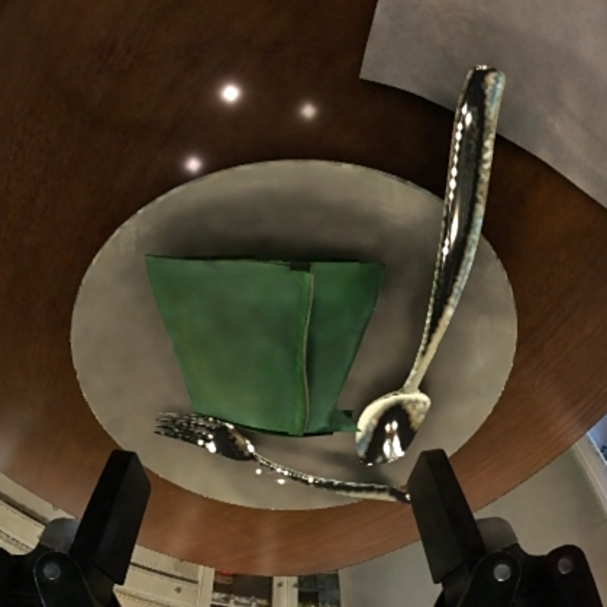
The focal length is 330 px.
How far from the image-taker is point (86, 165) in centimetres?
10.9

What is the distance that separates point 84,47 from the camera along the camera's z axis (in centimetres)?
8.2

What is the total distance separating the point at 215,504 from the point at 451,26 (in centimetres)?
36.8

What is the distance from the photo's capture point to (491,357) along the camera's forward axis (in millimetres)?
147

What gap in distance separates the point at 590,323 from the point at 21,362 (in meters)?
0.40

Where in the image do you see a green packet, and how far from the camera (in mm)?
(289, 349), 122 mm

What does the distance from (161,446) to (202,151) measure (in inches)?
6.69

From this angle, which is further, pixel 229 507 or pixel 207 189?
pixel 229 507

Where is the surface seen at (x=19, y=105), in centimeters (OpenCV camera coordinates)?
(-12.9, -9.0, 8.8)

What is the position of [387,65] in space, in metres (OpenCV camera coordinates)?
(0.033, -0.086, 0.096)

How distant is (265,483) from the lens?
0.20 m

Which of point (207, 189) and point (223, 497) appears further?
point (223, 497)

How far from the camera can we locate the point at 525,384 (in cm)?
19.5

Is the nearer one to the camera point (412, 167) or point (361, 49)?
point (361, 49)

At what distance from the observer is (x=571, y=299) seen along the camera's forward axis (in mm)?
161

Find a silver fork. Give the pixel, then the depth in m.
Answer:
(226,446), 0.185 m

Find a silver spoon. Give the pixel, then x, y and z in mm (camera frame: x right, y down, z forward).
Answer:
[465,186], at (54, -37, 93)

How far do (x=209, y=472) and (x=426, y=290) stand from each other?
0.574ft

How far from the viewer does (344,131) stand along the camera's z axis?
4.41 inches

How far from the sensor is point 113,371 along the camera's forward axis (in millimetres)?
147
